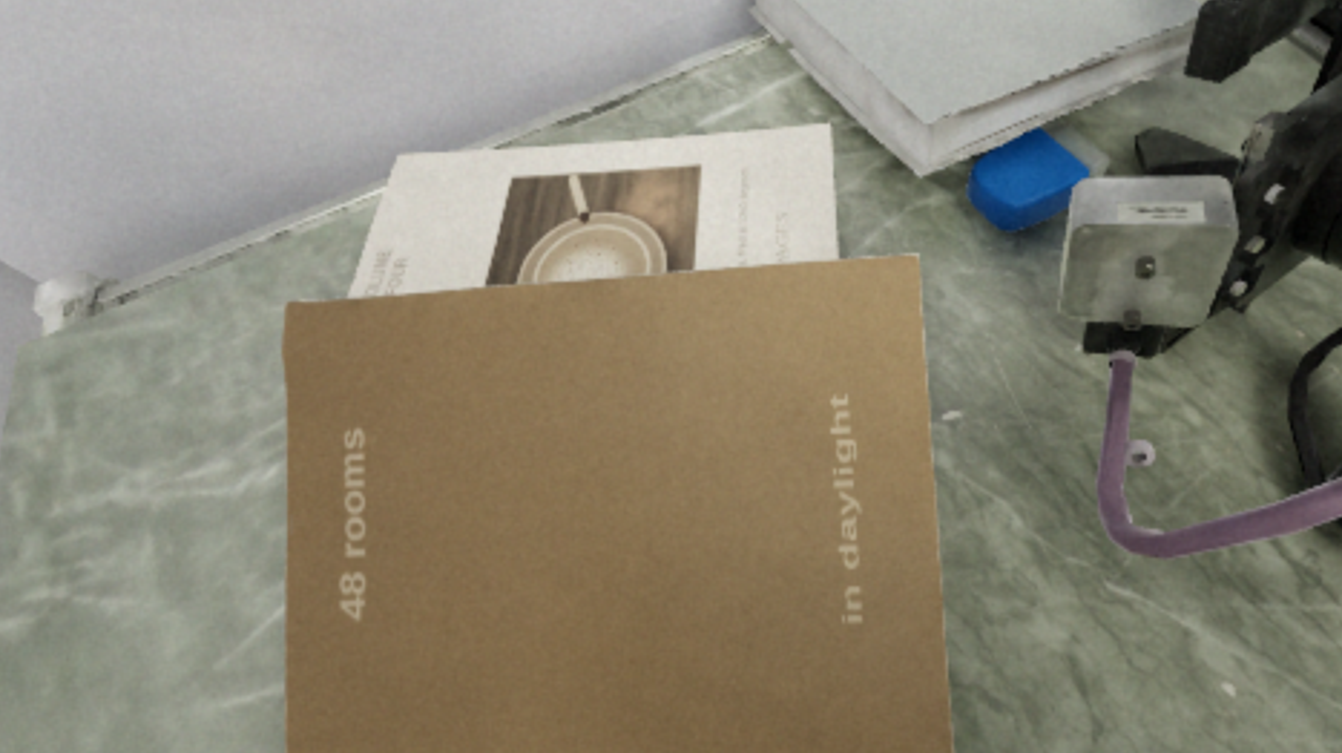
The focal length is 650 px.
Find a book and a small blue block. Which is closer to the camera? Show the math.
Book: pixel (512, 579), depth ≈ 20.7 cm
Small blue block: pixel (1033, 193), depth ≈ 30.0 cm
Compare the depths: 20.7 < 30.0
Answer: book
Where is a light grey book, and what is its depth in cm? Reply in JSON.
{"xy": [886, 4], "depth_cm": 34.1}
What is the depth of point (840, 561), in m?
0.196
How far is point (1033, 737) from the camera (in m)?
0.221
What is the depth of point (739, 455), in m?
0.201
